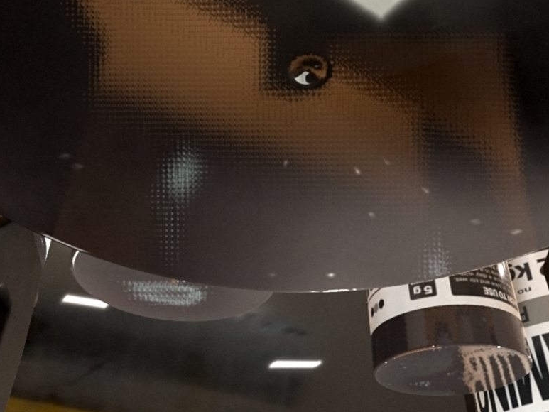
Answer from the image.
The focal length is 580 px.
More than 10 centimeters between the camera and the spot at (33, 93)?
Nope.
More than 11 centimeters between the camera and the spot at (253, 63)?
Nope.
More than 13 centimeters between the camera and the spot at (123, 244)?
Nope.
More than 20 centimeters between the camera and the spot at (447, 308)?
Yep.
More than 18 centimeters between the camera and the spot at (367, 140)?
Nope.
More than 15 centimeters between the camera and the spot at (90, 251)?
Nope.
